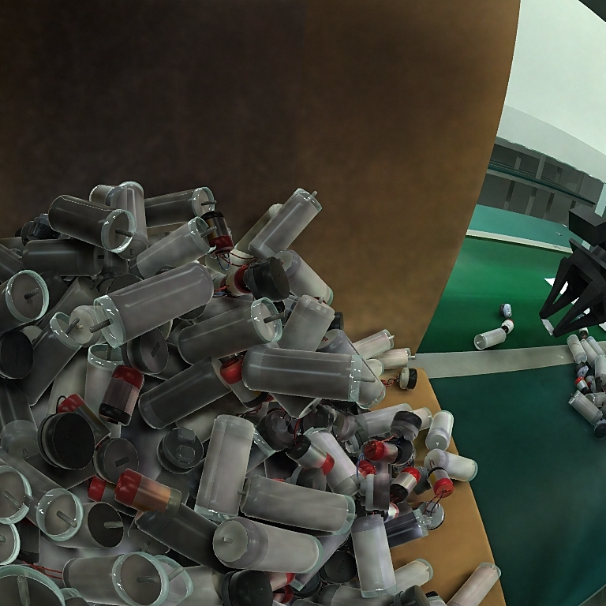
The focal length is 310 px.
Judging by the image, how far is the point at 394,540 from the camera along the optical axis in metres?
0.151

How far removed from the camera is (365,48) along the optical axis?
151 mm

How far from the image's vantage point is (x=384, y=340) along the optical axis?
29.8 centimetres

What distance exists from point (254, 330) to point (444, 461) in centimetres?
18.1

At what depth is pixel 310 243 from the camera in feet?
0.779

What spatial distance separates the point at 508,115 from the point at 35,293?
521 millimetres

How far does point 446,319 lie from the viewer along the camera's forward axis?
0.424 metres

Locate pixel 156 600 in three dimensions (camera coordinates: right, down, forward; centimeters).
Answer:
(-4.9, 9.9, 6.2)

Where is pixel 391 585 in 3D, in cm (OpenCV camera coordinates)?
(4.9, 15.5, 11.7)

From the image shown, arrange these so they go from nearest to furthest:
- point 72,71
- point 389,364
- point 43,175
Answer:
point 72,71
point 43,175
point 389,364

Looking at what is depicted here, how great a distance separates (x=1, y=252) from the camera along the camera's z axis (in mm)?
123

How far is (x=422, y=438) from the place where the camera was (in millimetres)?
258

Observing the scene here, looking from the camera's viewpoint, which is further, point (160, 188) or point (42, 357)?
point (160, 188)

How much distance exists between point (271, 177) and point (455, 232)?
0.165 m

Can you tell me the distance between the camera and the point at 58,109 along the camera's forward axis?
14.7 centimetres

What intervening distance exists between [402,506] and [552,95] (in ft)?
2.048

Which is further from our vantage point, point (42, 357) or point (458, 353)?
point (458, 353)
